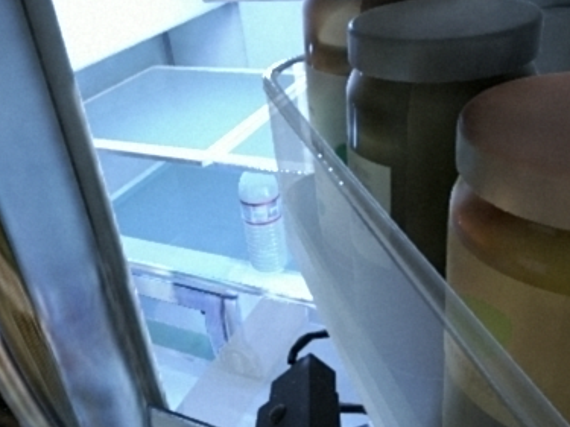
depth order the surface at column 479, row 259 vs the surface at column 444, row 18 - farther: surface at column 444, row 18
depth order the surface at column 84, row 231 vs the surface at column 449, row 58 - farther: surface at column 84, row 231
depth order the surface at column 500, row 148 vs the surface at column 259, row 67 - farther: surface at column 259, row 67
